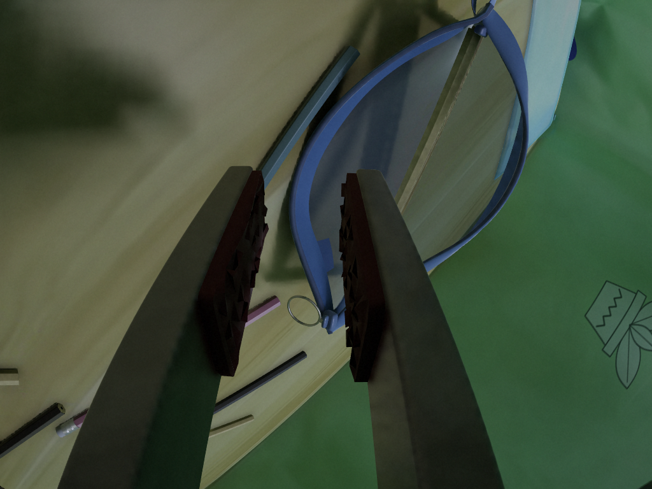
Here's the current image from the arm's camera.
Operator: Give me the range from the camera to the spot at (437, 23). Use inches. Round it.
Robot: Roughly 7 inches.
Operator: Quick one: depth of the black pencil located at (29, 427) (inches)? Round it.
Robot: 5 inches from the camera.
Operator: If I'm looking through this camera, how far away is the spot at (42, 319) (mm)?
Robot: Close to 117 millimetres.
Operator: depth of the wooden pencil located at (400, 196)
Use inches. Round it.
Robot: I'd say 8 inches.
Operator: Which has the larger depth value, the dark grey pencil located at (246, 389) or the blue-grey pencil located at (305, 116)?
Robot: The dark grey pencil is farther.
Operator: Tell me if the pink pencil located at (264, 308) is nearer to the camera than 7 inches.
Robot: no
